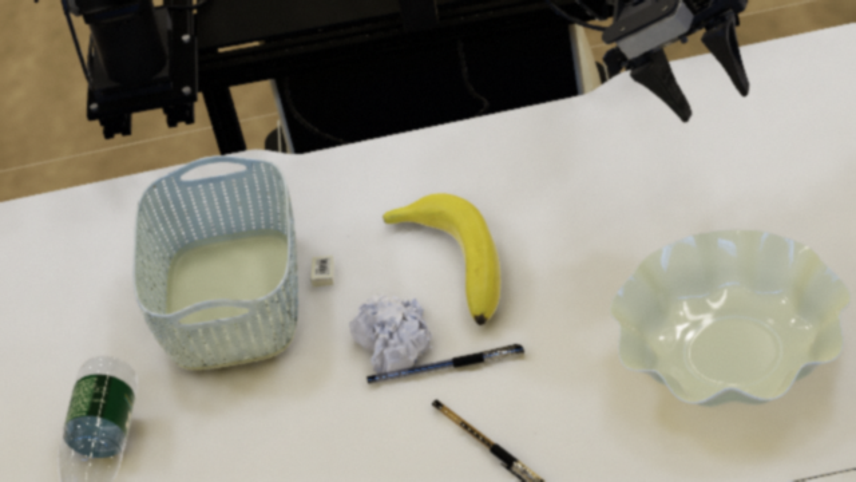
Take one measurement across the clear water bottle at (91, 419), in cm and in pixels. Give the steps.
Actual size ≈ 5.8 cm
Edge pixels: (67, 414), (128, 428)
Size in the image = √((128 - 67)² + (428 - 414)²) = 63 px
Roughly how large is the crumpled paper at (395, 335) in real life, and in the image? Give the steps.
Actual size ≈ 7.9 cm
Edge pixels: (371, 296), (413, 364)
Size in the image = √((413 - 371)² + (364 - 296)²) = 80 px
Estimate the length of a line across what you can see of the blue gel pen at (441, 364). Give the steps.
Actual size ≈ 11.3 cm
Edge pixels: (367, 380), (483, 356)
Size in the image = √((483 - 367)² + (380 - 356)²) = 118 px
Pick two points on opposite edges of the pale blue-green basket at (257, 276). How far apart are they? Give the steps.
Actual size ≈ 16.3 cm
Edge pixels: (132, 266), (296, 258)
Size in the image = √((296 - 132)² + (266 - 258)²) = 164 px
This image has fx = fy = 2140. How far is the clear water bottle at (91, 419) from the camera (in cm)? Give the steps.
Distance from the camera = focal length × actual size / size in the image = 2140 × 5.8 / 63 = 197.0 cm
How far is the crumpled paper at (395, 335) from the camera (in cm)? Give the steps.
Distance from the camera = focal length × actual size / size in the image = 2140 × 7.9 / 80 = 211.3 cm
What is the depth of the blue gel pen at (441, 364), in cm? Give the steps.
Distance from the camera = focal length × actual size / size in the image = 2140 × 11.3 / 118 = 204.9 cm
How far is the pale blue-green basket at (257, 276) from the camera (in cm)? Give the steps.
Distance from the camera = focal length × actual size / size in the image = 2140 × 16.3 / 164 = 212.7 cm
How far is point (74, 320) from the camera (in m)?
2.159
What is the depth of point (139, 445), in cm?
202.1
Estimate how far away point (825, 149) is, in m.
2.164
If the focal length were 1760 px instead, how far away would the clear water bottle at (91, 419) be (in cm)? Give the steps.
Distance from the camera = focal length × actual size / size in the image = 1760 × 5.8 / 63 = 162.0 cm
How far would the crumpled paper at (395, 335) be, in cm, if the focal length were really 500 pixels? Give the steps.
Distance from the camera = focal length × actual size / size in the image = 500 × 7.9 / 80 = 49.4 cm
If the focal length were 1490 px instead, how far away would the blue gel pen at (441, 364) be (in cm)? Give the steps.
Distance from the camera = focal length × actual size / size in the image = 1490 × 11.3 / 118 = 142.7 cm
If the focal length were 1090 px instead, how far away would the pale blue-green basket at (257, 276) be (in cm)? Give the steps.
Distance from the camera = focal length × actual size / size in the image = 1090 × 16.3 / 164 = 108.3 cm
